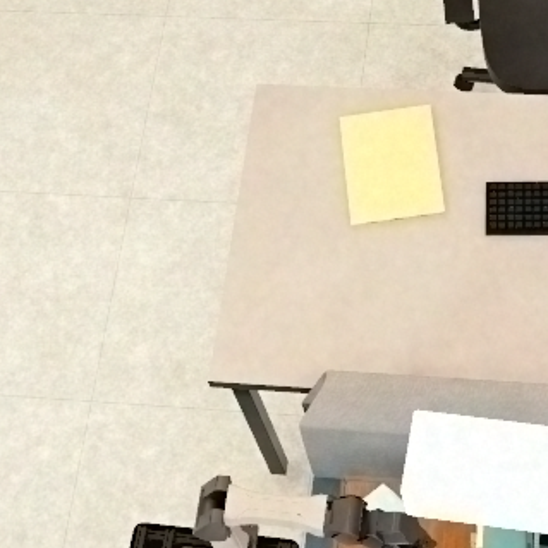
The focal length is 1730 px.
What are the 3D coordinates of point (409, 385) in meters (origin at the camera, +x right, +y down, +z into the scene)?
(0.280, 0.230, 3.569)

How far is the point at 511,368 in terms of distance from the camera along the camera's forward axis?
3.64 meters

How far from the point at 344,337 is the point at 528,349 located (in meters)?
0.40

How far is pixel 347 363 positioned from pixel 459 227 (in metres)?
0.40

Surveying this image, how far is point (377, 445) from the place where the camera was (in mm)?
3650

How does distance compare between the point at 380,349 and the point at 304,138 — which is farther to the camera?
the point at 304,138

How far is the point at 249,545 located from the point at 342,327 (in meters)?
0.56

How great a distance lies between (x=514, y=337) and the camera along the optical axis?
12.036 feet

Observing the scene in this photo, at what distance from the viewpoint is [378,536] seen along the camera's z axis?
3.11 meters

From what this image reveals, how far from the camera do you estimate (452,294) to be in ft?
12.25

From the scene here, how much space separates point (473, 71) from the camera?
4692 mm

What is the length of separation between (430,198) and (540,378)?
491mm

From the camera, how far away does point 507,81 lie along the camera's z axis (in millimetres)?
4219

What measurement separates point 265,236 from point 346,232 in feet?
0.59

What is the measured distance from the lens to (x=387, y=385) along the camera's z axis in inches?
140.85

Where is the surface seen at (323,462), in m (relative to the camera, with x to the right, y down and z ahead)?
(0.108, 0.409, 3.768)

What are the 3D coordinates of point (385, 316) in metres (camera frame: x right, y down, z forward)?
(0.241, 0.093, 3.735)

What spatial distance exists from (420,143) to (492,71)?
1.493 feet

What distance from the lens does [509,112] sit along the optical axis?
12.814ft
